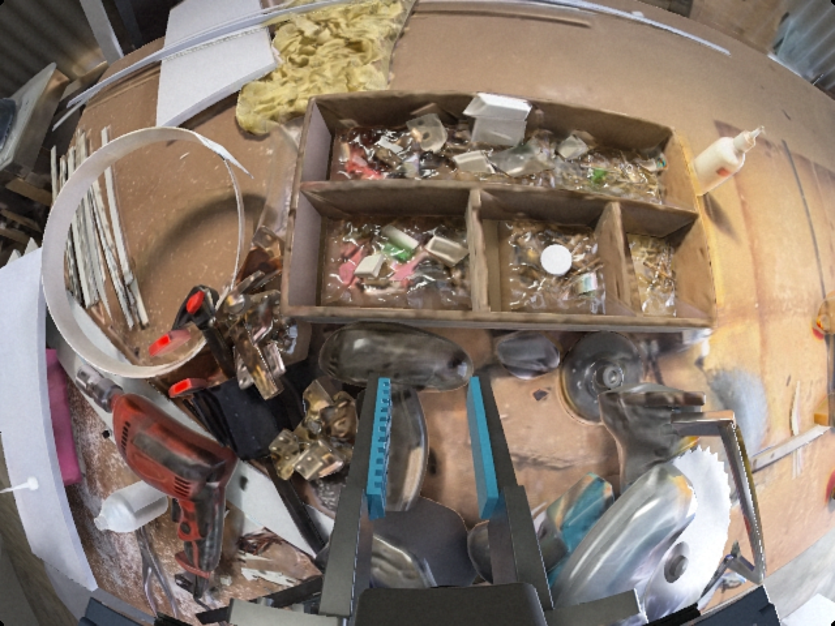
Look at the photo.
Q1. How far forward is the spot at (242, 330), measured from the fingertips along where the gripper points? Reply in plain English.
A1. Depth-wise, along the approach, the spot at (242, 330) lies in front of the fingers by 142 mm.

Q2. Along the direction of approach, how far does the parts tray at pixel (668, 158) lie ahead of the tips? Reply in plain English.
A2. The approach depth from the fingertips to the parts tray at pixel (668, 158) is about 240 mm.

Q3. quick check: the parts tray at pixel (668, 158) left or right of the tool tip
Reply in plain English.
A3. In the photo, the parts tray at pixel (668, 158) is found to the right of the gripper.

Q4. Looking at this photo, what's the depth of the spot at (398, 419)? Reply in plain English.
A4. From the lens, the spot at (398, 419) is about 258 mm away.

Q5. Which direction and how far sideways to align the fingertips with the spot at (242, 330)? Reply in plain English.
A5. Lining my fingers up with the spot at (242, 330) takes a sideways move of 160 mm left.

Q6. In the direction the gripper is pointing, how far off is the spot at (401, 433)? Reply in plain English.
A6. The axial distance from the jaws to the spot at (401, 433) is 71 mm.

